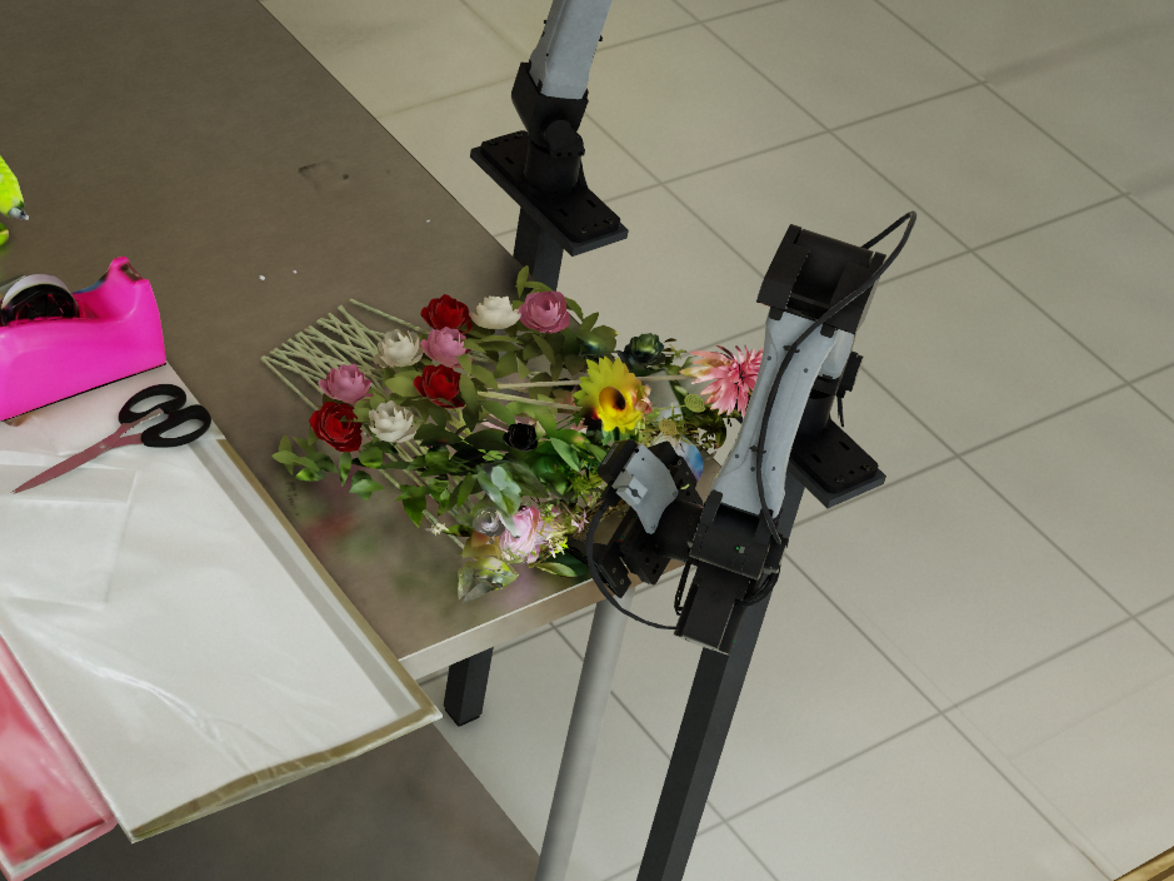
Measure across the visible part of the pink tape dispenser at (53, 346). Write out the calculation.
Actual span ≈ 13.4 cm
Endpoints: (29, 275), (71, 397)
Span in the image = √((71 − 29)² + (397 − 275)²) = 129 px
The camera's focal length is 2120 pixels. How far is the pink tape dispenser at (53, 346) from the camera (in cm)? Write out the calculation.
Depth = focal length × actual span / span in the image = 2120 × 13.4 / 129 = 220.2 cm
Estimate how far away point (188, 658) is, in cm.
192.8
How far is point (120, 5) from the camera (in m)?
2.647
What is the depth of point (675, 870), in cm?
282.9
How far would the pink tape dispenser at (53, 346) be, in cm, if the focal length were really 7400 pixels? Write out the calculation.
Depth = focal length × actual span / span in the image = 7400 × 13.4 / 129 = 768.7 cm
